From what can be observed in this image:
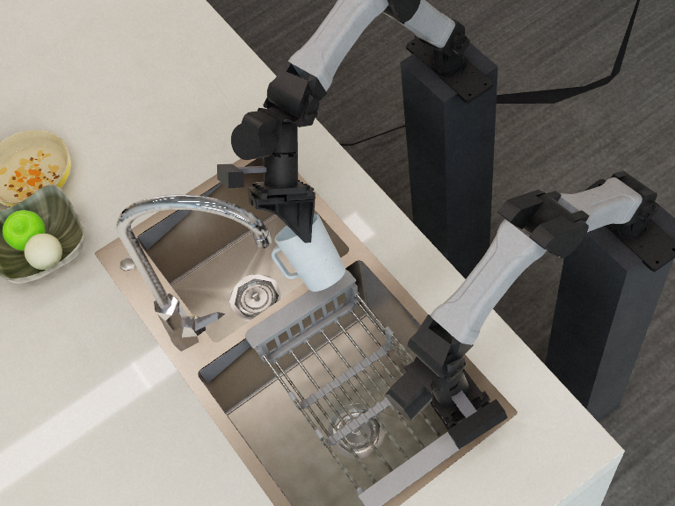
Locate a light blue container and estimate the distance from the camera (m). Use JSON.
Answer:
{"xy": [315, 265], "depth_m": 1.646}

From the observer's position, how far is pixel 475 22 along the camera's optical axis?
10.249 ft

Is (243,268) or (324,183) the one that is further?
(243,268)

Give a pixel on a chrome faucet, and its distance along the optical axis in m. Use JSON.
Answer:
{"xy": [189, 203], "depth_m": 1.335}

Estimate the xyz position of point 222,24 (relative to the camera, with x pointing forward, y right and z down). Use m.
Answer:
(2.135, -0.254, -0.507)

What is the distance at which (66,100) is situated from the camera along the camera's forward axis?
6.792 feet

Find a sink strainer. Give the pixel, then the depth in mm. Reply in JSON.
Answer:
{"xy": [261, 295], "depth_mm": 2001}

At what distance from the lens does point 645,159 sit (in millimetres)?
2782

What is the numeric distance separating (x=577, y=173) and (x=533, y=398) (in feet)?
4.315

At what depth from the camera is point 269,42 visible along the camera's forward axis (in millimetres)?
3179

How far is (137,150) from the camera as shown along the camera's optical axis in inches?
77.87

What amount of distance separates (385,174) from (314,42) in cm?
134.3

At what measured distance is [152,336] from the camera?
5.747ft

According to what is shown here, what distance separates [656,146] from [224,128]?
1421 mm

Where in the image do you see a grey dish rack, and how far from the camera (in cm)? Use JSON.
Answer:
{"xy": [440, 447], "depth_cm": 158.1}

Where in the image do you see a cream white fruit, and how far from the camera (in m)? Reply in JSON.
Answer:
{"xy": [42, 256], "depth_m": 1.785}

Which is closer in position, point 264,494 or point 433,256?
point 264,494

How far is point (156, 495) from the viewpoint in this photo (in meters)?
1.598

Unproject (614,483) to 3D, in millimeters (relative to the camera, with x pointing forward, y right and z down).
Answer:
(2318, 667, 555)

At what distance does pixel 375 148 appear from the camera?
2910 millimetres

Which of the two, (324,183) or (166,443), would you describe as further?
(324,183)

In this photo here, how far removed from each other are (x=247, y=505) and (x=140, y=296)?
0.457 metres
